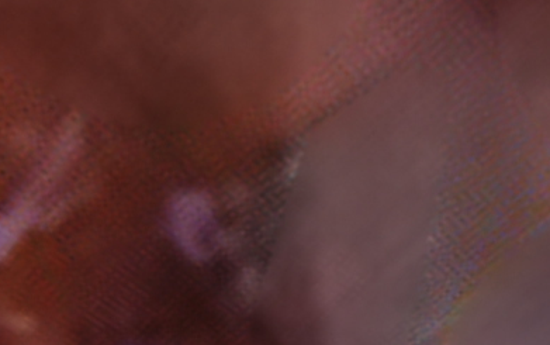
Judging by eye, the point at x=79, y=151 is 69 mm from the camera.
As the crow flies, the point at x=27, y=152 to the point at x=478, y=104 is 70 mm.
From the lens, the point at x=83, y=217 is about 73 mm away.
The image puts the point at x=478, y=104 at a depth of 78 mm.
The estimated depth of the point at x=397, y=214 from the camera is 82 mm.
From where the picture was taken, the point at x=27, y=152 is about 68 mm away.
